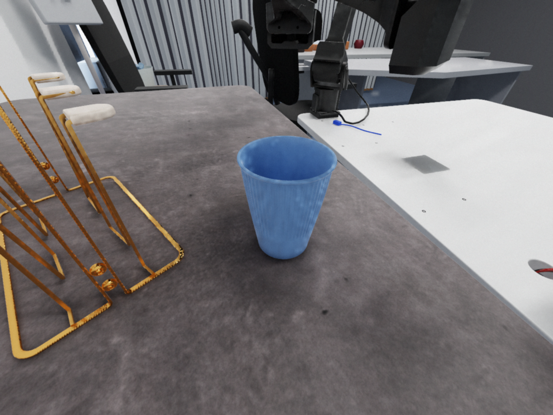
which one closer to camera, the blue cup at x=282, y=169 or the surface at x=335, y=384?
The surface at x=335, y=384 is the nearer one.
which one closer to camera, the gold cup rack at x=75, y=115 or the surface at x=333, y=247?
The gold cup rack at x=75, y=115 is the nearer one.
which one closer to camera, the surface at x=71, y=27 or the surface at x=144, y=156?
The surface at x=144, y=156 is the nearer one.
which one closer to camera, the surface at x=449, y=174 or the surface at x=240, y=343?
The surface at x=240, y=343 is the nearer one.
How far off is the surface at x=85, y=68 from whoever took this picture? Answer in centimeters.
Estimated at 134 centimeters.
